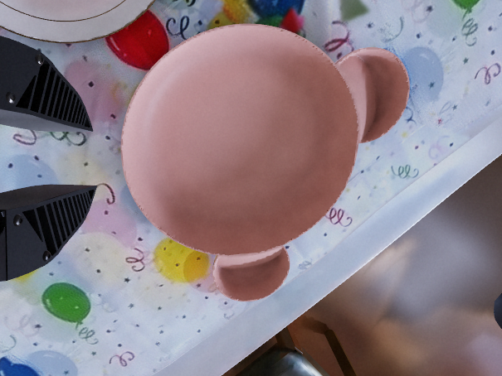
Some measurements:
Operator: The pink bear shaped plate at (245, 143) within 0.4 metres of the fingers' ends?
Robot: Yes.
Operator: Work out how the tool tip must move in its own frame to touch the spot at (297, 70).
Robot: Right by 0.112 metres / up by 0.066 metres / forward by 0.131 metres.
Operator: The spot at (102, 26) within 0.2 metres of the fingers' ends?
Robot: Yes.
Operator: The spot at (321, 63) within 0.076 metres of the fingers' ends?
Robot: No.
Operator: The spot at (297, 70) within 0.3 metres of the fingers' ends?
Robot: Yes.
